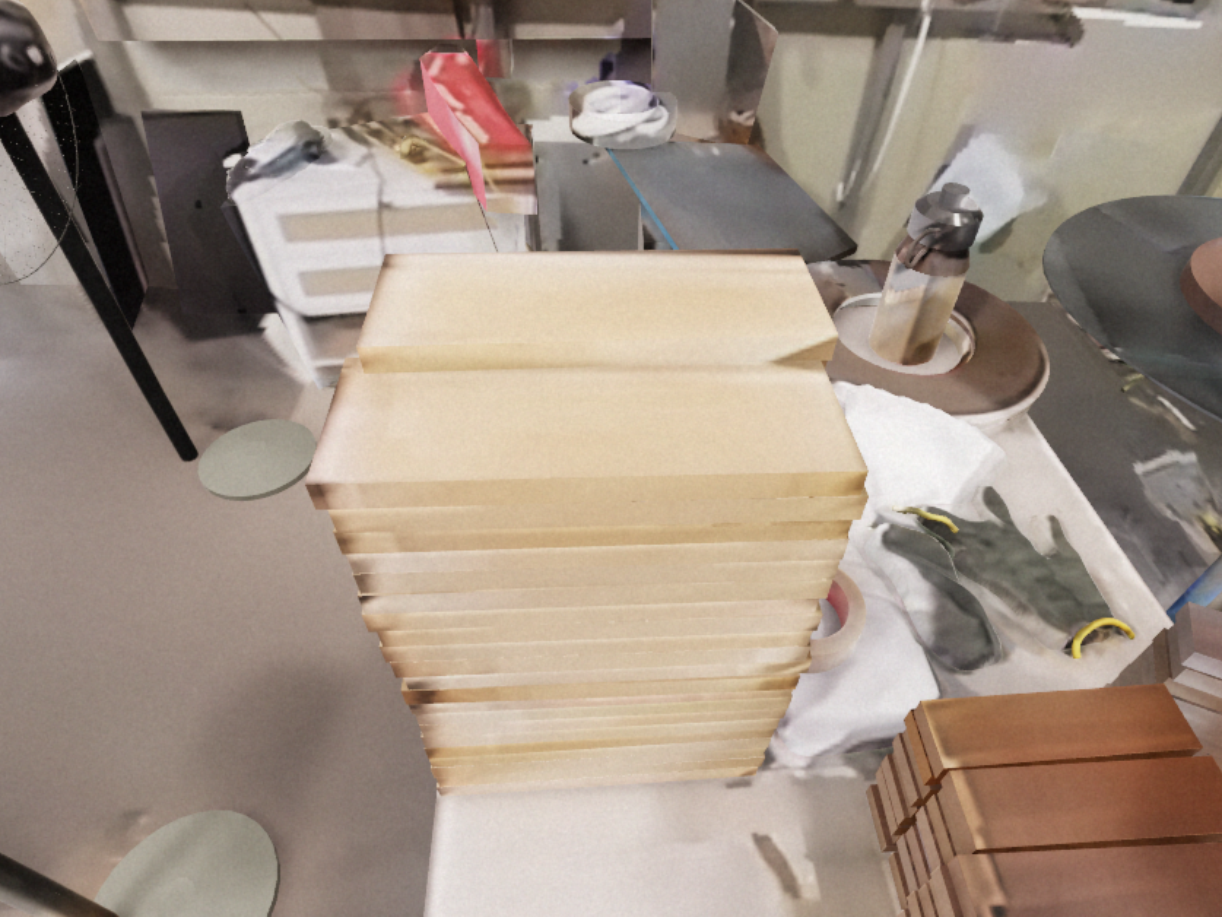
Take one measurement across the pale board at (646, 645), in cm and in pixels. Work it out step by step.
Actual size ≈ 25.5 cm
Endpoints: (381, 652), (808, 641)
Size in the image = √((808 − 381)² + (652 − 641)²) = 427 px
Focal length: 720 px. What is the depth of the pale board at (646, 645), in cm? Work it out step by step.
Distance from the camera = focal length × actual size ÷ size in the image = 720 × 25.5 ÷ 427 = 43.0 cm
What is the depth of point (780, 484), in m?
0.340
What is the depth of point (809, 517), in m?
0.359
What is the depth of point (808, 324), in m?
0.392
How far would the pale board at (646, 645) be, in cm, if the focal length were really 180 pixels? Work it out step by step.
Distance from the camera = focal length × actual size ÷ size in the image = 180 × 25.5 ÷ 427 = 10.7 cm
